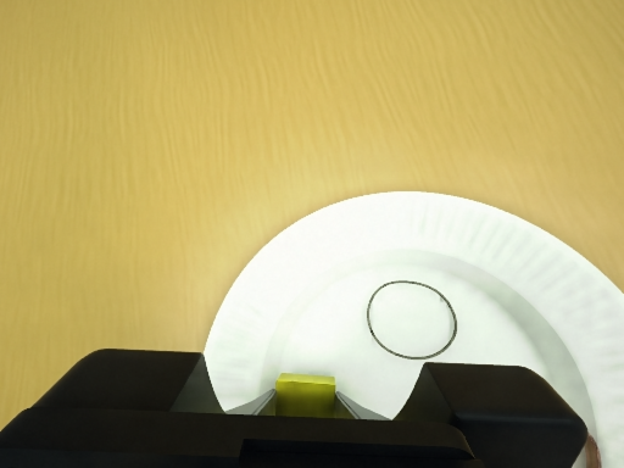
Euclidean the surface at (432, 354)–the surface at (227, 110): 0.214 meters
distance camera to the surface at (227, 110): 0.209 meters
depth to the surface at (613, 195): 0.164 meters
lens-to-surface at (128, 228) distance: 0.196 meters
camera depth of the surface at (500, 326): 0.154 meters
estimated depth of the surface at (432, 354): 0.154 meters
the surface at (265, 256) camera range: 0.159 meters
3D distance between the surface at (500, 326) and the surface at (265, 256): 0.137 meters
